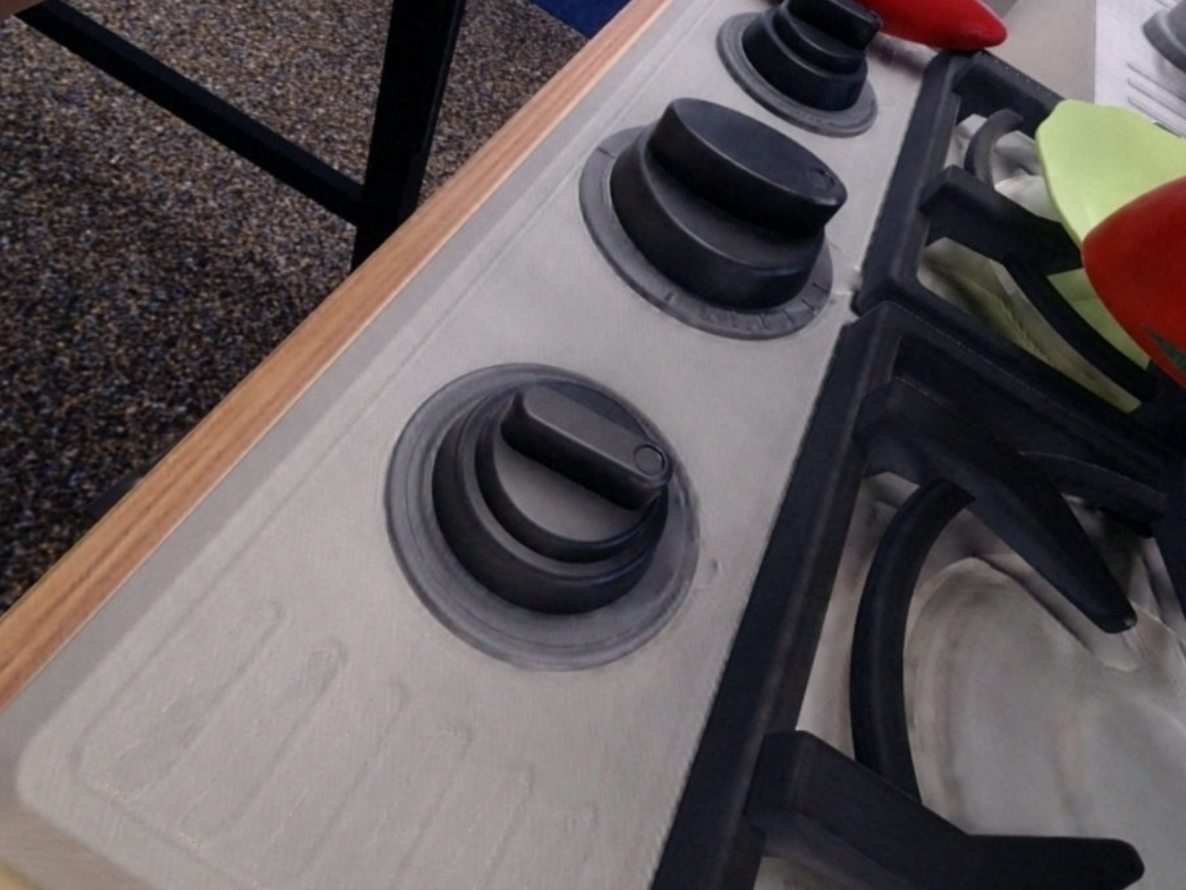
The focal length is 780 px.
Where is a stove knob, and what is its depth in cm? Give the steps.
Pixel: (703, 223)
Edges: (619, 153), (819, 254)
Size in pixels = √((819 − 619)² + (254 − 153)²) = 224 px
True size ≈ 4.5 cm
Depth = focal length × true size / size in pixels = 780 × 4.5 / 224 = 15.7 cm
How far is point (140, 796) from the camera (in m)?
0.084
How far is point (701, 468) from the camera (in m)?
0.132
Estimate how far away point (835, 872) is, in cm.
9.1
